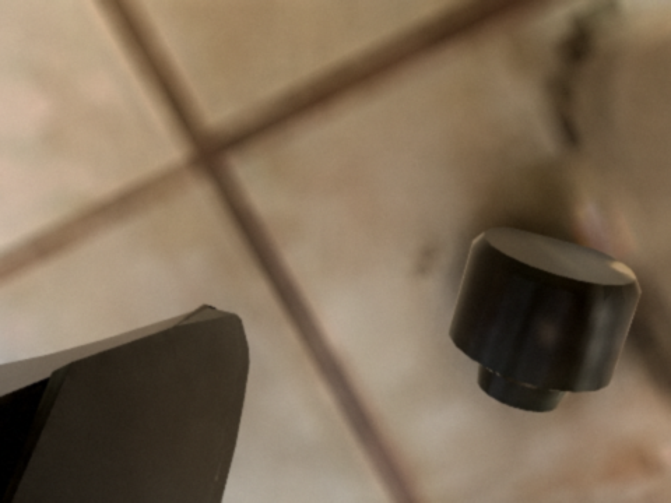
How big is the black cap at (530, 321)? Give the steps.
Real size ≈ 3.0 cm
Edges: (455, 301), (623, 346)
Apparent size = sqrt((623 - 455)^2 + (346 - 301)^2) = 174 px
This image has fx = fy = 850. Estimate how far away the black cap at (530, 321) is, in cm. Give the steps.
Depth = focal length * real size / apparent size = 850 * 3.0 / 174 = 14.7 cm
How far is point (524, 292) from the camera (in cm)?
13.9
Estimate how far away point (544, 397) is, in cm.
15.1
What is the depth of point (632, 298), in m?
0.144
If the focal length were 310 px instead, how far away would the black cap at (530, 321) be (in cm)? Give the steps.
Depth = focal length * real size / apparent size = 310 * 3.0 / 174 = 5.3 cm
